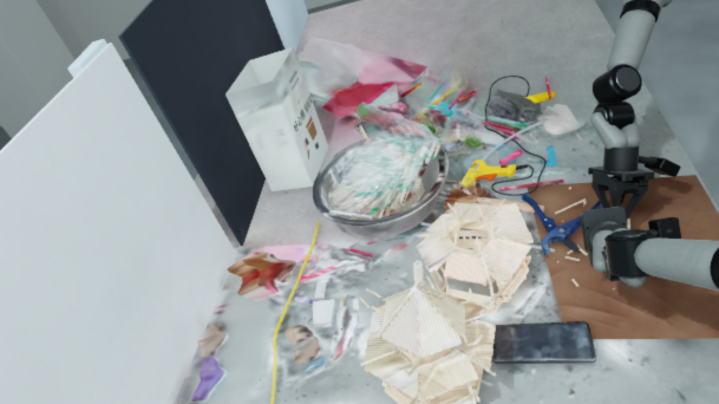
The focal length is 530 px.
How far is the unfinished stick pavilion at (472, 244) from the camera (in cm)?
101.0
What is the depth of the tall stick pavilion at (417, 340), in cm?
88.5
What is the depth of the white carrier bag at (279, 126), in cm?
148.5
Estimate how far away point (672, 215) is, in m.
1.065
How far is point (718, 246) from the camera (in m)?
0.645
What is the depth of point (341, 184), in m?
1.384
